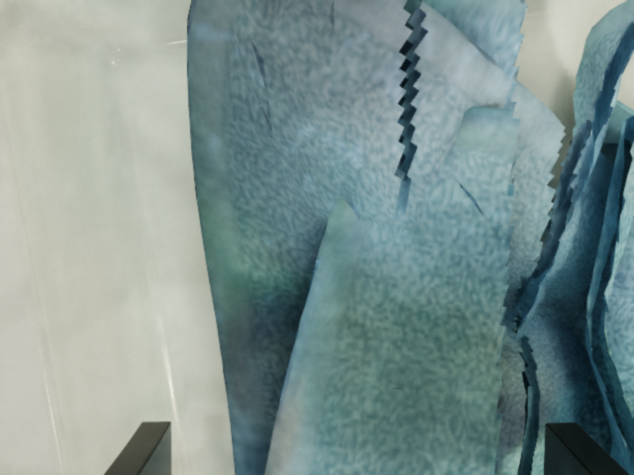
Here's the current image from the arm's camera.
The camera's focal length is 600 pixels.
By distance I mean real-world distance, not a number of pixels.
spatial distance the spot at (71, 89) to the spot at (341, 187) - 100mm
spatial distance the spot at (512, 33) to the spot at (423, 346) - 73mm
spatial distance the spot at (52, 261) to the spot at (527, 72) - 160mm
